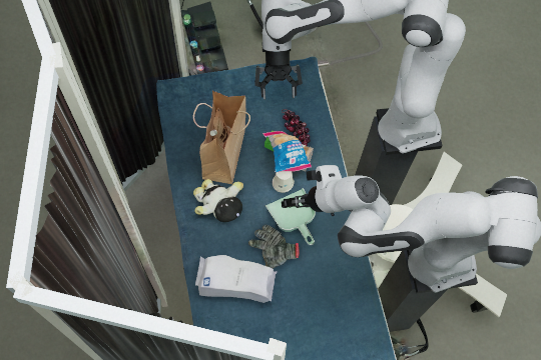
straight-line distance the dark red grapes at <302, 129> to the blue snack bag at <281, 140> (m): 0.14
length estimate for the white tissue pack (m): 0.24
